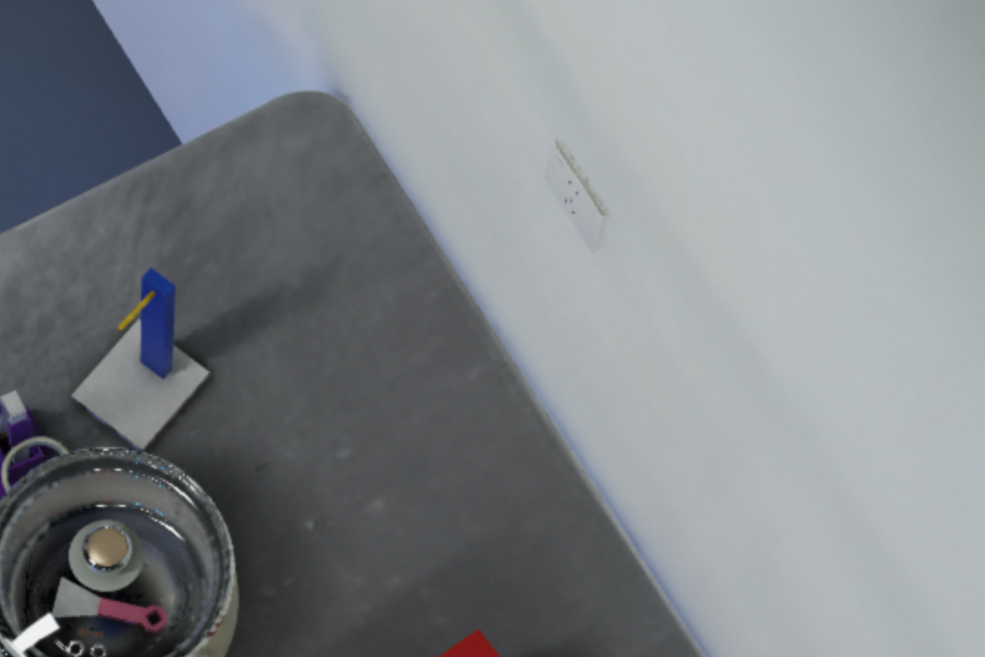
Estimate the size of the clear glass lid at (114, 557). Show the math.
Real size ≈ 23.6 cm
Edge pixels: (18, 654), (192, 479)
Size in the image = √((192 - 18)² + (654 - 479)²) = 247 px
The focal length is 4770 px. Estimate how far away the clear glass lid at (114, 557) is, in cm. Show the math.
Depth = focal length · real size / size in the image = 4770 · 23.6 / 247 = 455.8 cm
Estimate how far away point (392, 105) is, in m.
4.726
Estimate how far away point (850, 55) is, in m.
3.522
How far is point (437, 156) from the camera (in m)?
4.666
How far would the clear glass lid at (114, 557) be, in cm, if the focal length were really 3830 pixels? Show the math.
Depth = focal length · real size / size in the image = 3830 · 23.6 / 247 = 365.9 cm
